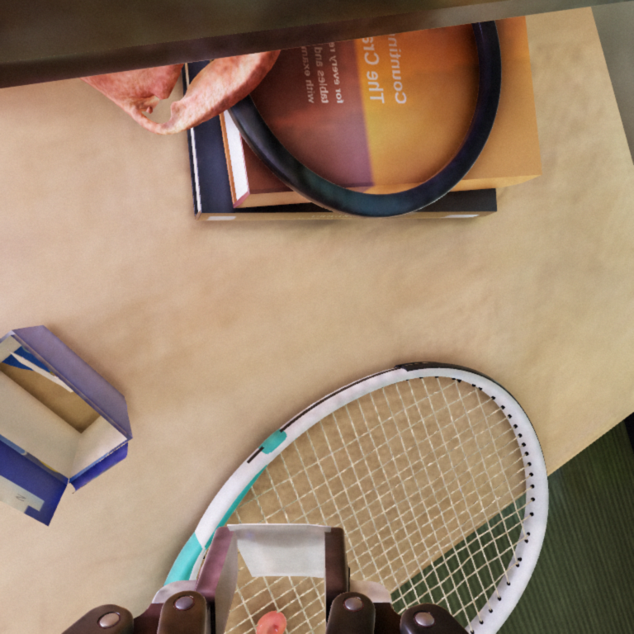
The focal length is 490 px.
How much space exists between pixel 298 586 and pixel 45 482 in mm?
243

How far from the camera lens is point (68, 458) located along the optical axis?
0.266m

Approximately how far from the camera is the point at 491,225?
1.521 ft

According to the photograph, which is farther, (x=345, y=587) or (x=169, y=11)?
(x=169, y=11)

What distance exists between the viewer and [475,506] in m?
0.459

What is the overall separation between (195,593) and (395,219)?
0.344 m

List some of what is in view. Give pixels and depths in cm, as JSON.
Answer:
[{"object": "racket", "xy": [242, 484], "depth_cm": 34.6}, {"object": "bandage strip", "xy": [305, 553], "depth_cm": 20.1}]

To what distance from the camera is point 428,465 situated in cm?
42.2

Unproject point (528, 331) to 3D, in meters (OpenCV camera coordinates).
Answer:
(0.210, 0.014, 0.483)

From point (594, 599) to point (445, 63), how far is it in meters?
1.883

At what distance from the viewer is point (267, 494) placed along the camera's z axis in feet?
1.249

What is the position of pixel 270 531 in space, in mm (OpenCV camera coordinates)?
(-17, 76, 173)

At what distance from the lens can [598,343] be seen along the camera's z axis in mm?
521

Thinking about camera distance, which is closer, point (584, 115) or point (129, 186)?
point (129, 186)

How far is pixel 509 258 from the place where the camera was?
1.550 feet

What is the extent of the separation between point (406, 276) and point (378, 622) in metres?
0.324

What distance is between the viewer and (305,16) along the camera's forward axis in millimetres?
195

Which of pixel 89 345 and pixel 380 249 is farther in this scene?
pixel 380 249
